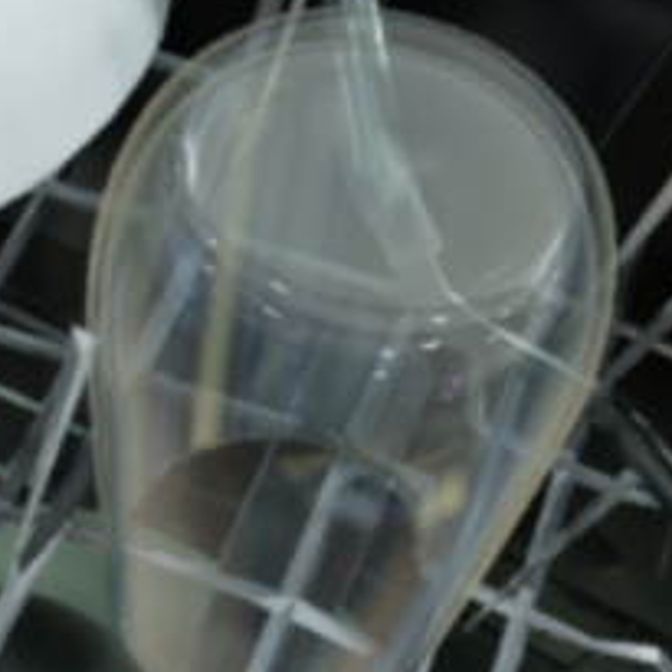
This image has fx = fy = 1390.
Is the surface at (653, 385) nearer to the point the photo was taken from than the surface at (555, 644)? nope
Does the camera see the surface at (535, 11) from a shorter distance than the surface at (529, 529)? yep
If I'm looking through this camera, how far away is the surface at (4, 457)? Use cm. 78.7
